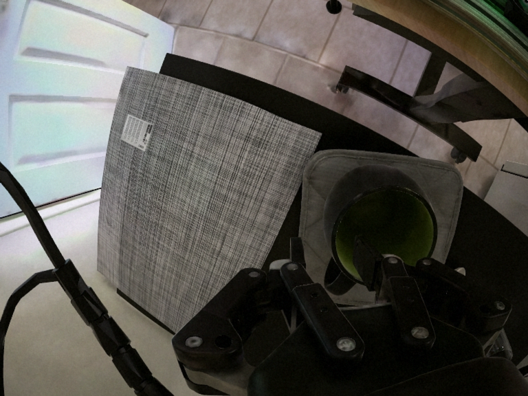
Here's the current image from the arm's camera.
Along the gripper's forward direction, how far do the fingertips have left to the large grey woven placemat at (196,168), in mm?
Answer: 177 mm
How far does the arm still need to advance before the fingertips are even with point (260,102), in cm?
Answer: 15.9 cm
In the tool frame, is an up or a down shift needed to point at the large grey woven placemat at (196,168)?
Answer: up
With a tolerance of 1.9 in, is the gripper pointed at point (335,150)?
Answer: no
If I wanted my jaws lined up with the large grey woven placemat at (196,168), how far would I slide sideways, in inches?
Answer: left: 5.7 in
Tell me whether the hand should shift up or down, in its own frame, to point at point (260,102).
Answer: up
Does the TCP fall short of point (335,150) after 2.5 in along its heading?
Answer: yes
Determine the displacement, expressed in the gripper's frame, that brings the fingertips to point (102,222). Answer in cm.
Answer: left: 37.6 cm, down: 7.8 cm, forward: 22.9 cm
